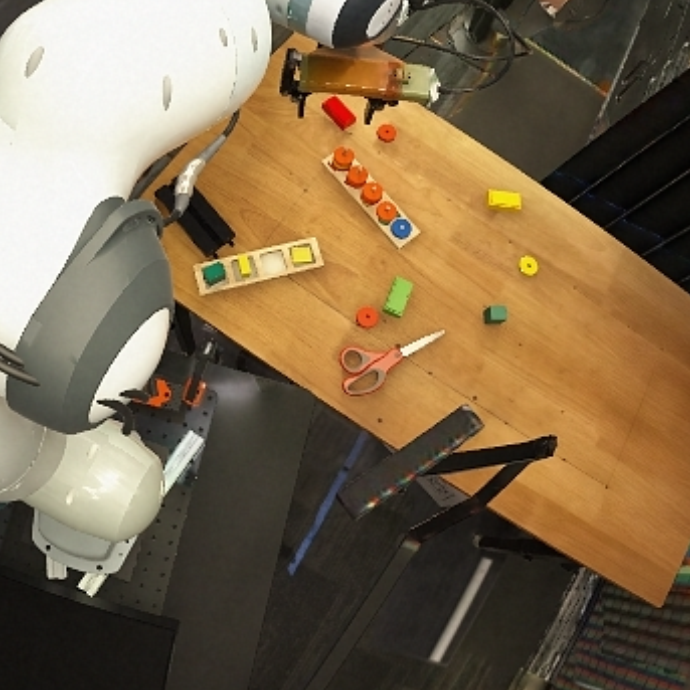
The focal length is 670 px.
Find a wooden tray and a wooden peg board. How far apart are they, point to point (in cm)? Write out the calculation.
Wooden tray: at (280, 256), depth ≈ 111.9 cm
Wooden peg board: at (385, 198), depth ≈ 118.8 cm
Gap across the image ≈ 20.8 cm
Depth gap = 118.8 − 111.9 = 6.9 cm
Total distance = √(gap across the image² + depth gap²) = √(20.8² + 6.9²) = 21.9 cm
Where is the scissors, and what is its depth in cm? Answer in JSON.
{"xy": [379, 359], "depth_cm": 110.1}
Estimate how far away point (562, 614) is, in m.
1.857
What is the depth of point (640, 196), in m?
1.398
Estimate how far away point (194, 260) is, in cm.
108.8
